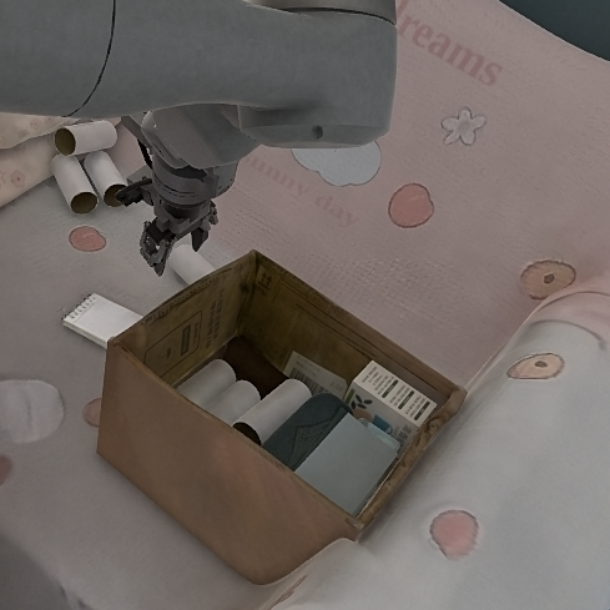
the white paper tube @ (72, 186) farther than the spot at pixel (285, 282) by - 256 mm.
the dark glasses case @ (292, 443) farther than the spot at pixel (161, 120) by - 127 mm.
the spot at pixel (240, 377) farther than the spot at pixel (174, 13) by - 699 mm.
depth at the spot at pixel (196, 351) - 900 mm.
